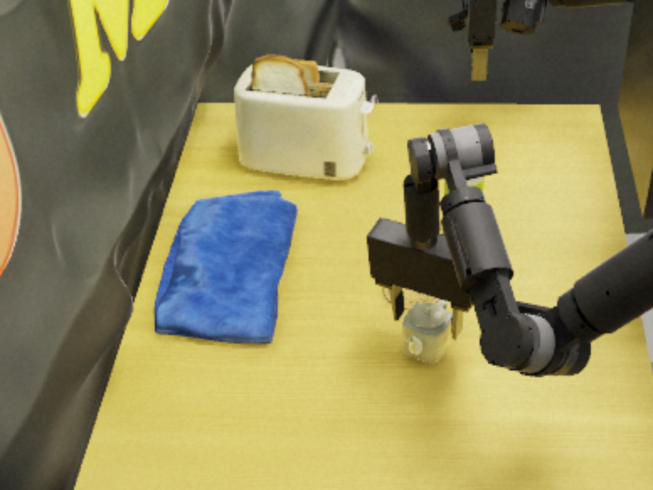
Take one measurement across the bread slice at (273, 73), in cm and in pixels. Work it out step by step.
Real size ≈ 9.8 cm
Edge pixels: (250, 71), (304, 77)
Apparent size = √((304 - 250)² + (77 - 71)²) = 54 px
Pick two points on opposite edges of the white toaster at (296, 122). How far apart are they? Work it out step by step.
Real size ≈ 23.7 cm
Edge pixels: (236, 122), (366, 122)
Apparent size = 366 - 236 = 130 px
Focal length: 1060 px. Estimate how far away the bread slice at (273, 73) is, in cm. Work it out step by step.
Depth = focal length × real size / apparent size = 1060 × 9.8 / 54 = 192.4 cm
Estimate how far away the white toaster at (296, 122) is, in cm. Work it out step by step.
Depth = focal length × real size / apparent size = 1060 × 23.7 / 130 = 193.2 cm
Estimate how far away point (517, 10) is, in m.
1.872
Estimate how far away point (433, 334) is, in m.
1.539
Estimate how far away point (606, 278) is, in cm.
117.4
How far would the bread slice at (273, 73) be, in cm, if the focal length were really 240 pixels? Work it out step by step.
Depth = focal length × real size / apparent size = 240 × 9.8 / 54 = 43.6 cm
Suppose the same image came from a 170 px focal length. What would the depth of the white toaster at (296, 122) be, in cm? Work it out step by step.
Depth = focal length × real size / apparent size = 170 × 23.7 / 130 = 31.0 cm
